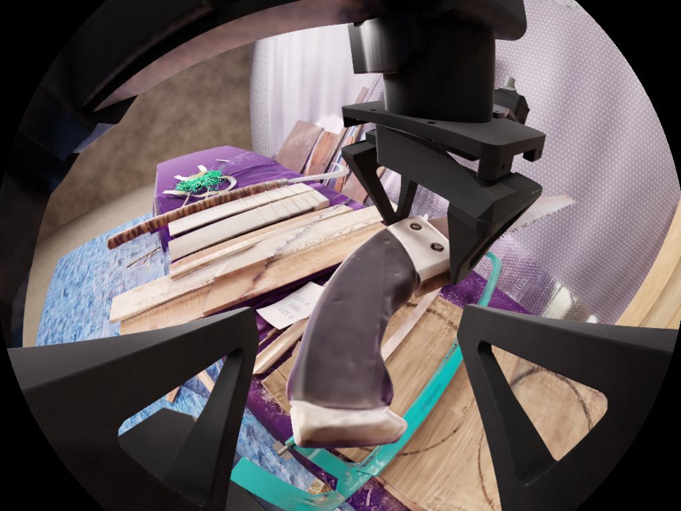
Query: How much more remote from the camera is the long pale plank at pixel column 367, row 217 than the hand saw at pixel column 338, row 401? Round it.
Result: Around 46 centimeters, I think.
Query: Tell me the distance from the camera to point column 381, row 311. Round it.
Result: 11 centimeters.
Query: Give me the depth of the leaning wooden planks at pixel column 306, row 140. Round it.
Result: About 148 centimeters.
